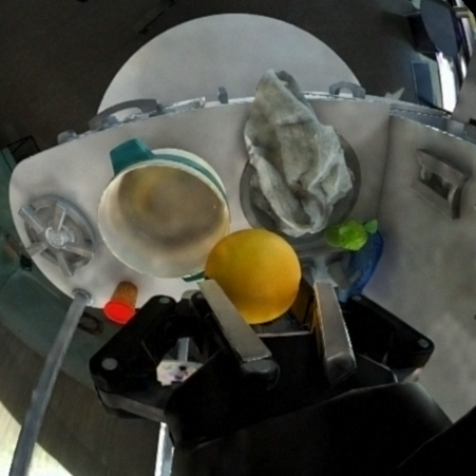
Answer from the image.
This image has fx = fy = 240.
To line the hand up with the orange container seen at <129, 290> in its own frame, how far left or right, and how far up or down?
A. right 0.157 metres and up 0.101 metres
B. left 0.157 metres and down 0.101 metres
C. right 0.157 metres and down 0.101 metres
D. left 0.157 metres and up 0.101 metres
B. left 0.157 metres and down 0.101 metres

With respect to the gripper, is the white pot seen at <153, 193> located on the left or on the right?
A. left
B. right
A. left

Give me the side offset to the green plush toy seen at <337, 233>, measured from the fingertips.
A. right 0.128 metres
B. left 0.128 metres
A. right 0.128 metres

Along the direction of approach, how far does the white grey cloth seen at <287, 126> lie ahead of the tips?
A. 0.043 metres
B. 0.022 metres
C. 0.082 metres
C. 0.082 metres

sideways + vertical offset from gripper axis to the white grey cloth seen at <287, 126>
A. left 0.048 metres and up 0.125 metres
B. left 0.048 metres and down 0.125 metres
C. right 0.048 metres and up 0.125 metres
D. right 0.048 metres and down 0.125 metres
C. right 0.048 metres and up 0.125 metres

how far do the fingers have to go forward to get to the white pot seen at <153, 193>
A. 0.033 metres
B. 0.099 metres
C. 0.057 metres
B. 0.099 metres

